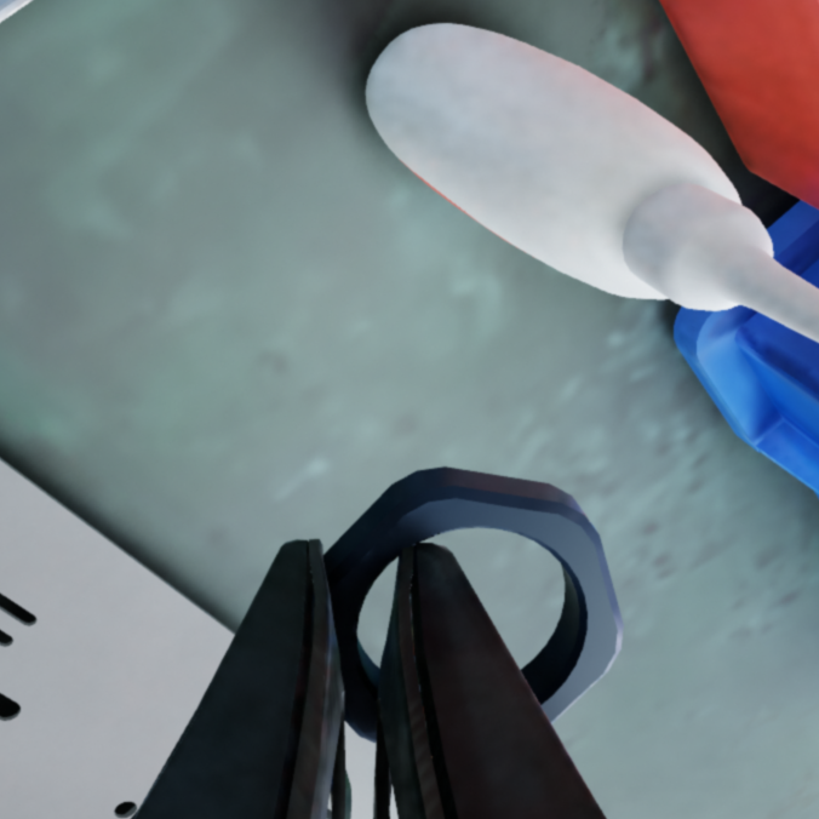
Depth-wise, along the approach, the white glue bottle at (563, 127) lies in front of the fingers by 62 mm.
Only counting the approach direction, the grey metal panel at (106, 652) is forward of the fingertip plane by 72 mm.
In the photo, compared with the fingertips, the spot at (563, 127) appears higher.
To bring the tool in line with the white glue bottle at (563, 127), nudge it right.
